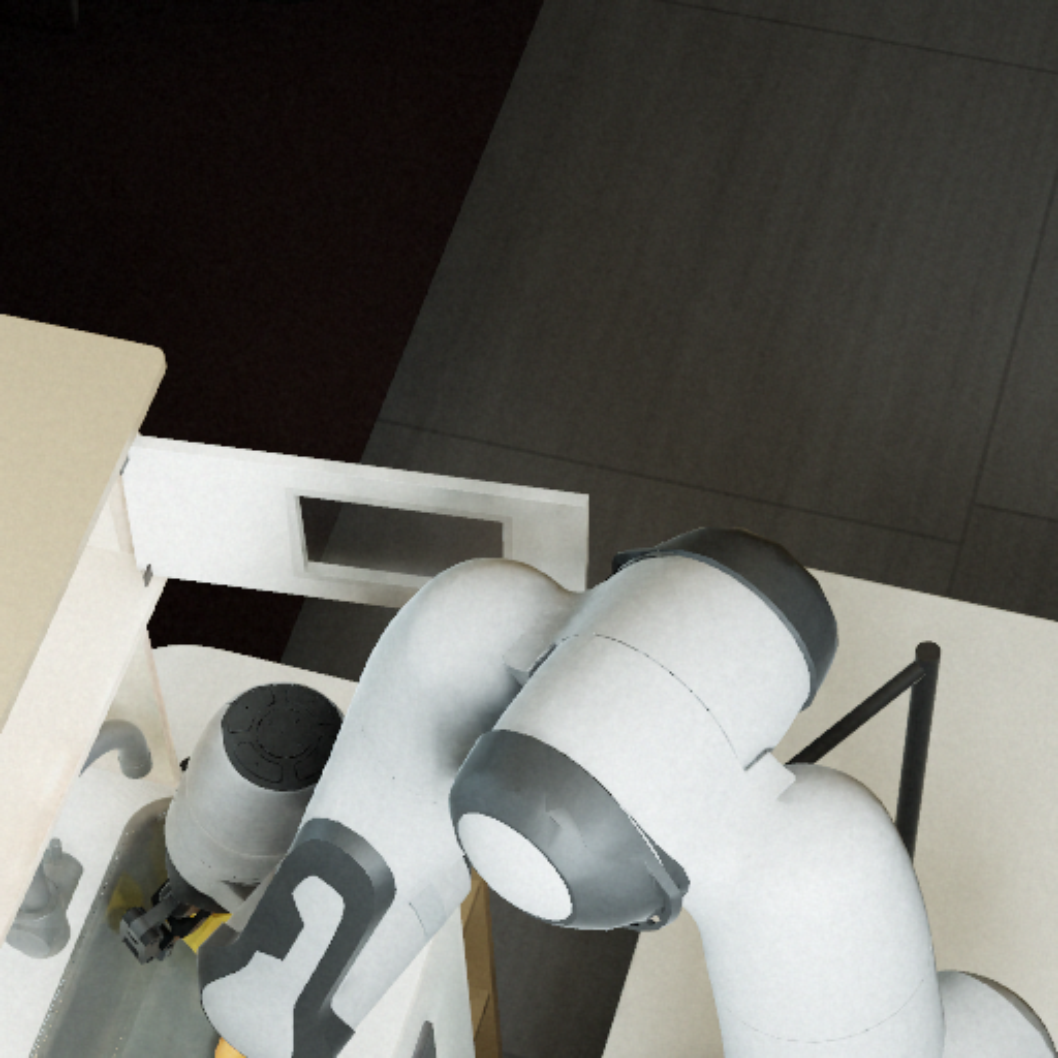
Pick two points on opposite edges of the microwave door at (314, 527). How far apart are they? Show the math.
Real size ≈ 26.9 cm
Endpoints: (126, 503), (586, 563)
Size in the image = √((586 − 126)² + (563 − 503)²) = 464 px
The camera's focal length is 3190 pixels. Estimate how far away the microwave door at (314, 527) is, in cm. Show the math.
Depth = focal length × real size / size in the image = 3190 × 26.9 / 464 = 184.9 cm
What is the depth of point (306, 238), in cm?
312.8
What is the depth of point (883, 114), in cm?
320.8
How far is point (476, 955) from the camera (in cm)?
238.2
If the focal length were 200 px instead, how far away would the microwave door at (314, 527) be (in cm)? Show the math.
Depth = focal length × real size / size in the image = 200 × 26.9 / 464 = 11.6 cm
